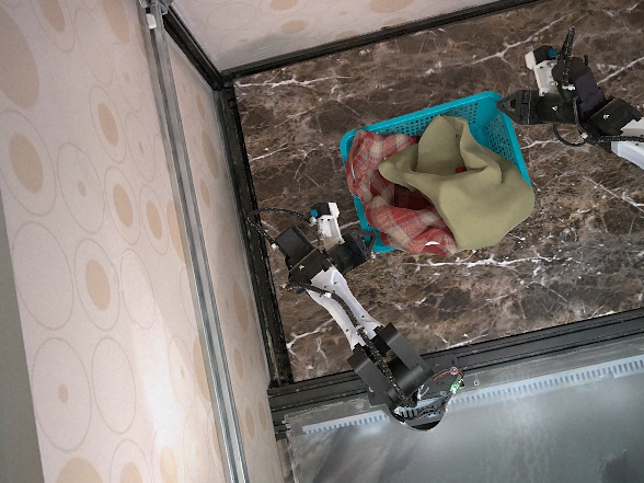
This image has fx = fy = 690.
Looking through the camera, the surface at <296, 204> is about 1.6 m away.
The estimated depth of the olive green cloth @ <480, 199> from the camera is 1.4 m.
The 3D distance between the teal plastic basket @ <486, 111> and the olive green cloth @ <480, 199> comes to 0.2 m.
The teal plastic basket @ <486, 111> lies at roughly 1.5 m from the camera.
